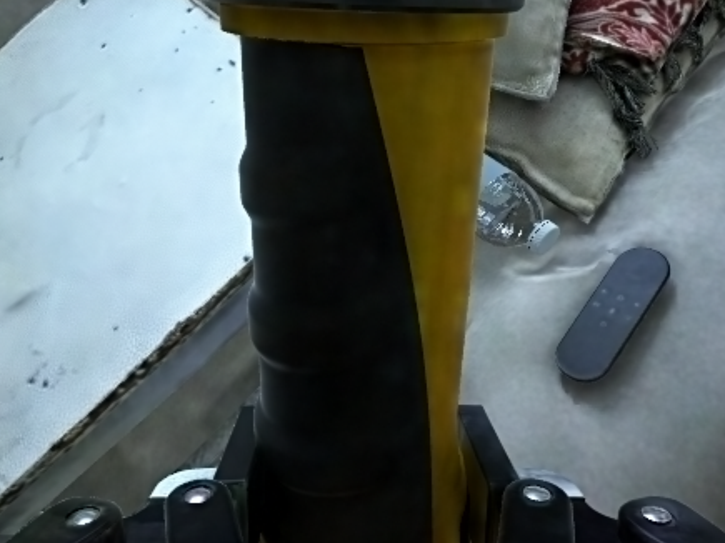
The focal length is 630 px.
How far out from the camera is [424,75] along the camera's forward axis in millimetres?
89

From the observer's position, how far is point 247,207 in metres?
0.11

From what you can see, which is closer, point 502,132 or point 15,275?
point 15,275

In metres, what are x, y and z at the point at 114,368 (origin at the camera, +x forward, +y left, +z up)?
(0.280, 0.111, -0.043)

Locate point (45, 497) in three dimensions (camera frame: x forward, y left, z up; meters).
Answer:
(0.317, 0.158, -0.112)

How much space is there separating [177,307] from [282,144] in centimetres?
20.2

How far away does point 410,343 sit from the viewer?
0.11m

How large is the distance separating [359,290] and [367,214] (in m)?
0.01

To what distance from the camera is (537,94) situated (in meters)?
0.49

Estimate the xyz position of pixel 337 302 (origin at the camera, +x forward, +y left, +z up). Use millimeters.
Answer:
(105, 4, -5)

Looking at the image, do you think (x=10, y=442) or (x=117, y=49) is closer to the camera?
(x=10, y=442)

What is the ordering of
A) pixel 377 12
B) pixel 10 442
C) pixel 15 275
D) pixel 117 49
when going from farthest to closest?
pixel 117 49 > pixel 15 275 > pixel 10 442 > pixel 377 12

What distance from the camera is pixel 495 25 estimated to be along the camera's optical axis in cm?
9.2

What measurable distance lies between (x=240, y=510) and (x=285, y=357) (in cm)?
3.5

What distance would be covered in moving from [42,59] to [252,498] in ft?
1.19

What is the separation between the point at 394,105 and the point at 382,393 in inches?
2.02

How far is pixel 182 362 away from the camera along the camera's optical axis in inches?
12.40

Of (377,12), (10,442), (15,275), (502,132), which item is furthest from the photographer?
(502,132)

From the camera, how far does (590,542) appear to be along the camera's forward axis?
11.3 centimetres

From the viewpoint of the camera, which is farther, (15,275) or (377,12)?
(15,275)

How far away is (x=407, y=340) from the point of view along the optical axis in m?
0.11

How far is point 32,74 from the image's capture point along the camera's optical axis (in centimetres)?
38.2

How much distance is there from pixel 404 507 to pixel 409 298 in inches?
1.83
